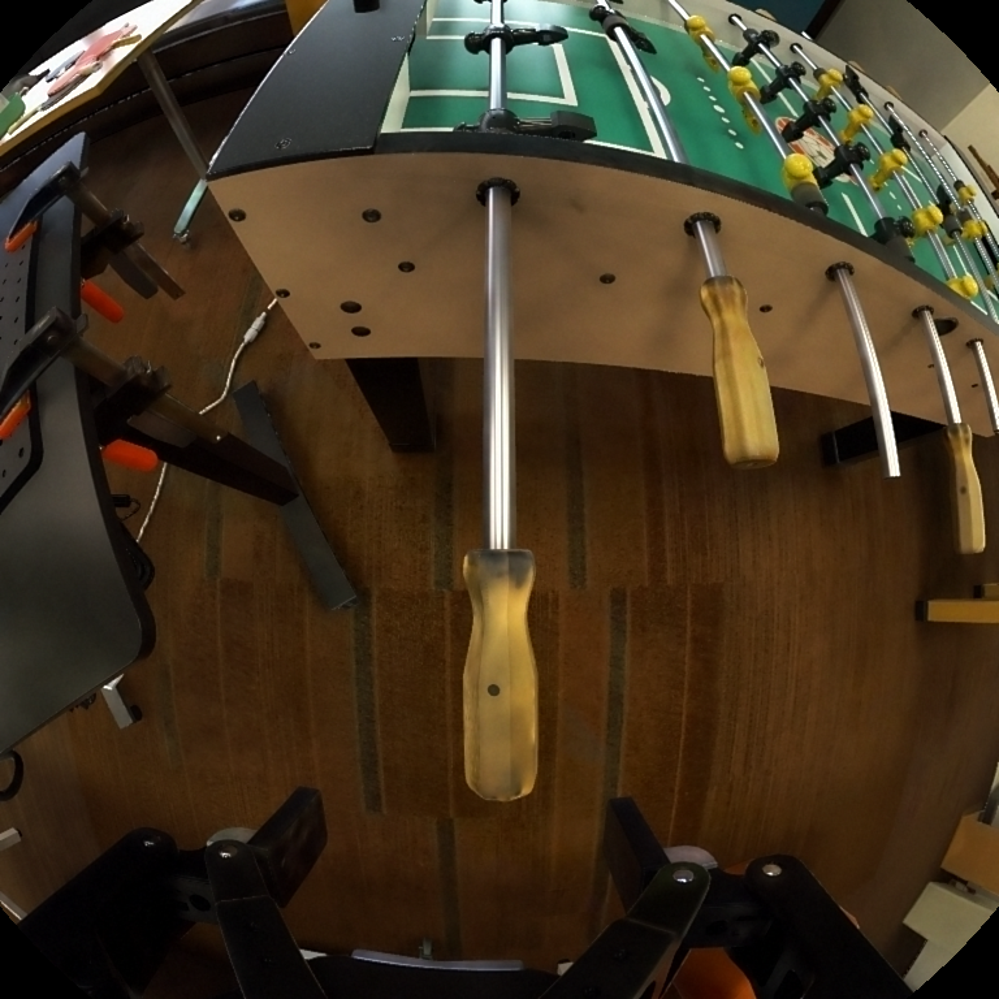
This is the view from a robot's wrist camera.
What's the along-axis gap between the gripper tips and the clamp @ 158,414?
(a) 0.078 m (b) 0.041 m (c) 0.146 m
=> c
Which of the spot at 150,370 and the spot at 284,303 is closer to the fingertips?
(a) the spot at 150,370 (b) the spot at 284,303
=> a
Does the end effector need a leftward or rightward shift to align with the clamp @ 158,414?
(a) right (b) left
=> b
